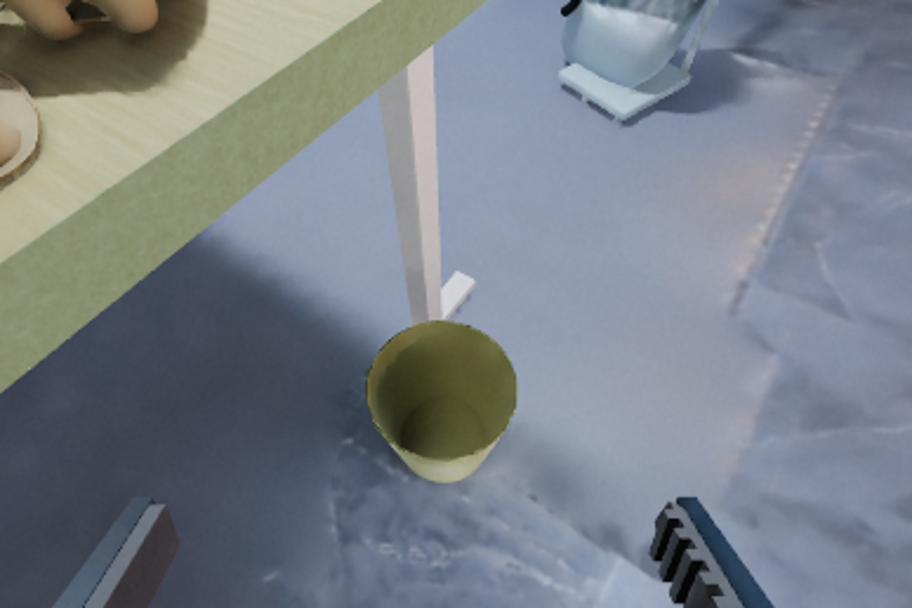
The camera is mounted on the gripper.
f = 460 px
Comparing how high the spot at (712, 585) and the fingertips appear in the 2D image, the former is lower.
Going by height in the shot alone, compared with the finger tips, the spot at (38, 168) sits higher.
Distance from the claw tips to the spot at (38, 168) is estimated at 22.0 cm.
